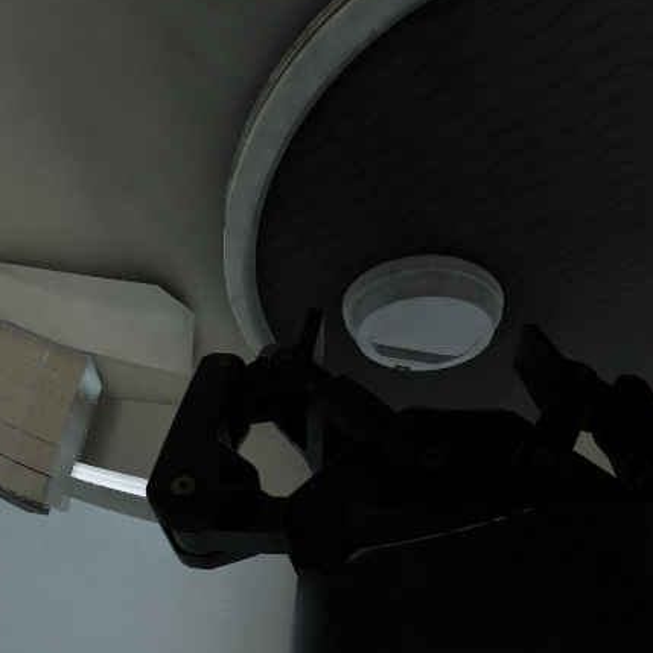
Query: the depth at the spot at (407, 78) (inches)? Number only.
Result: 4.2
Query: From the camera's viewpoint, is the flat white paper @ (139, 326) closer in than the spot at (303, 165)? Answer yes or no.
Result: no
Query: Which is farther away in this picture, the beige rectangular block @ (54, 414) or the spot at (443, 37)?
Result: beige rectangular block @ (54, 414)
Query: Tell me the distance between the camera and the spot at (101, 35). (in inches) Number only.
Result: 4.3
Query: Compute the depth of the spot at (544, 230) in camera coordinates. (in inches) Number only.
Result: 6.0
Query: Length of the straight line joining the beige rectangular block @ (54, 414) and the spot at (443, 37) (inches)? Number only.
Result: 16.7
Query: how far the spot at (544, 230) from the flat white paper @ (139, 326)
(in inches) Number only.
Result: 11.9
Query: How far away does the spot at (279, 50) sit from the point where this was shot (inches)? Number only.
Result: 4.8
